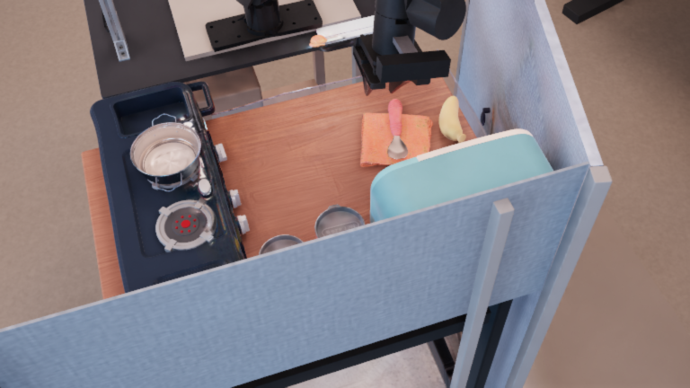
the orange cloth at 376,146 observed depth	45.1 in
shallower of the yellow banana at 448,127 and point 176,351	point 176,351
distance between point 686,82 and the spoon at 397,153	57.3 in
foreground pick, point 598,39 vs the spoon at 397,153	the spoon at 397,153
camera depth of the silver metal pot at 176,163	42.6 in
